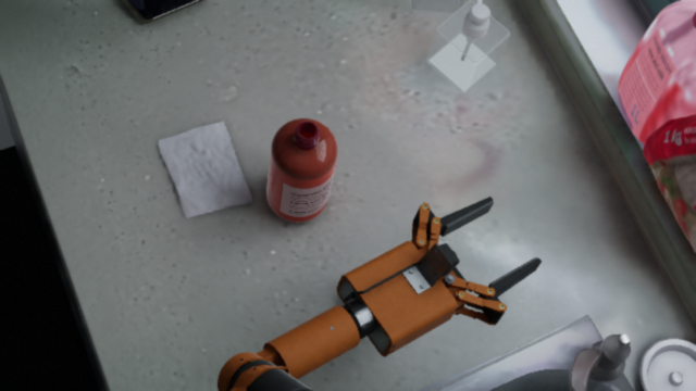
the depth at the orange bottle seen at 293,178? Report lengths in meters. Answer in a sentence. It's about 1.33 m away.
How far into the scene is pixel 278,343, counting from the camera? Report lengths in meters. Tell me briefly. 1.19 m from the camera.
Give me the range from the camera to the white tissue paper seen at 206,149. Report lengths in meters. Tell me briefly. 1.45 m, roughly.
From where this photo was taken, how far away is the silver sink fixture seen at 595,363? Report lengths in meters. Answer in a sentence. The camera is 1.35 m from the silver sink fixture seen at 595,363.
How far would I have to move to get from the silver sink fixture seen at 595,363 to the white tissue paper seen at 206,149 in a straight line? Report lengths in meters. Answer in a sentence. It comes to 0.48 m.
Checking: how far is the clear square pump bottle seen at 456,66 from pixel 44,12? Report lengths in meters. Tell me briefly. Looks like 0.48 m.
